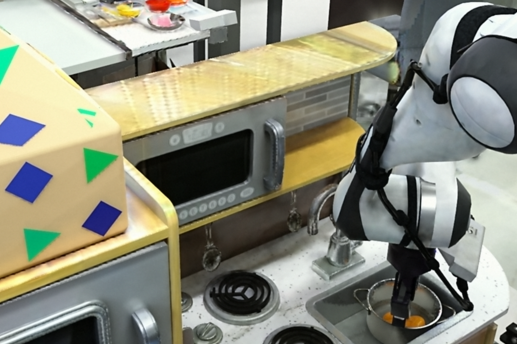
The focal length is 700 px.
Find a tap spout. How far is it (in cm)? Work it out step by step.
Pixel: (322, 197)
Edge pixels: (308, 233), (329, 184)
Size in the image = √((329 − 308)² + (233 − 184)²) = 53 px
Actual size ≈ 9.2 cm
Depth = focal length × actual size ÷ size in the image = 700 × 9.2 ÷ 53 = 121.5 cm
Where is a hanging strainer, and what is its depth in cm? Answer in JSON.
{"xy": [214, 258], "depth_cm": 122.1}
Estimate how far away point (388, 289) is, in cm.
130.0
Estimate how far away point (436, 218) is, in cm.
92.0
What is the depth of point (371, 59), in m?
1.12
